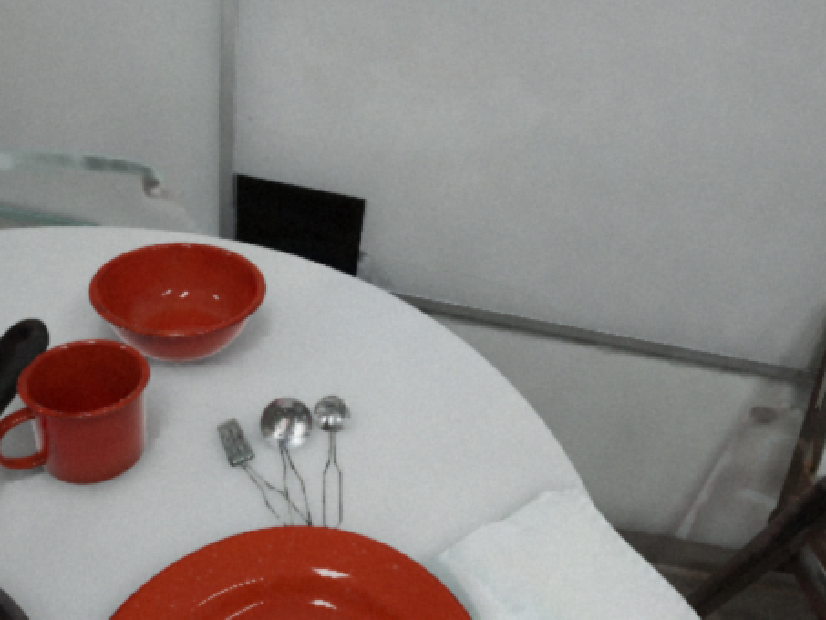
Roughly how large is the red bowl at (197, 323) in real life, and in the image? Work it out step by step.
Actual size ≈ 15.3 cm
Edge pixels: (91, 302), (260, 302)
Size in the image = 260 − 91 = 169 px
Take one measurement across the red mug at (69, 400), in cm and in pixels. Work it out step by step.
Actual size ≈ 11.0 cm
Edge pixels: (65, 481), (72, 341)
Size in the image = √((72 − 65)² + (481 − 341)²) = 140 px
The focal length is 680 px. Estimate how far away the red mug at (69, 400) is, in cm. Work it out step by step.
Distance = focal length × actual size ÷ size in the image = 680 × 11.0 ÷ 140 = 53.4 cm
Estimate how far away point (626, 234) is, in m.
1.05
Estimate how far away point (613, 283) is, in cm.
109.9
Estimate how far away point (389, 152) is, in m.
1.01
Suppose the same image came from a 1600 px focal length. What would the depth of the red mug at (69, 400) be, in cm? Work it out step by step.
Distance = focal length × actual size ÷ size in the image = 1600 × 11.0 ÷ 140 = 125.7 cm
